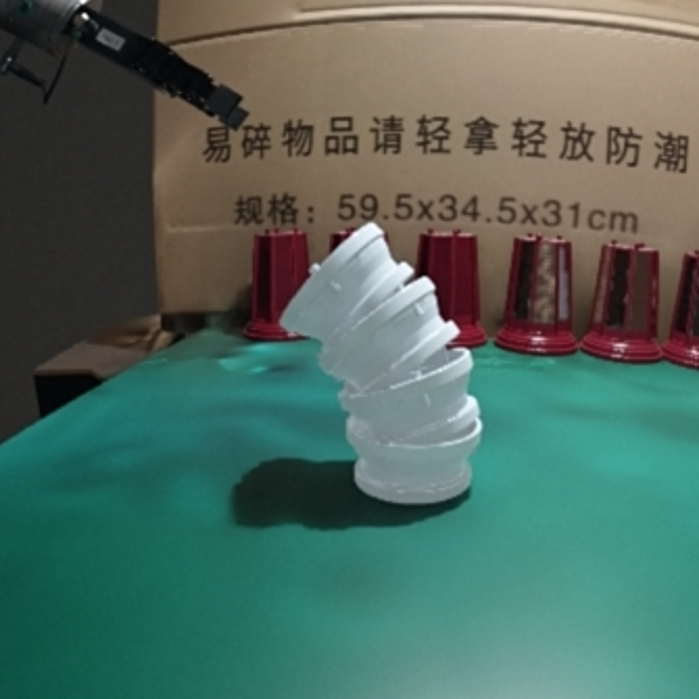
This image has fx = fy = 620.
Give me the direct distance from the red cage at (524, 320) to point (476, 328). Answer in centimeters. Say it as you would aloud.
five centimetres
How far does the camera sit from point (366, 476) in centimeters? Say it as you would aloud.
twenty-six centimetres
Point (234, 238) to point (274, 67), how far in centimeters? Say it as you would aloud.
eighteen centimetres
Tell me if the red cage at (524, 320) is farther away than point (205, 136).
no
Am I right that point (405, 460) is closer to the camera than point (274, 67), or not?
yes
